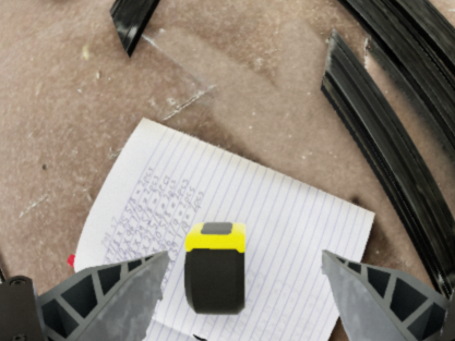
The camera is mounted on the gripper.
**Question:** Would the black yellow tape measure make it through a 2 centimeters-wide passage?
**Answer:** No

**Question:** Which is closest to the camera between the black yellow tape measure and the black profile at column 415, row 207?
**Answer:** The black yellow tape measure

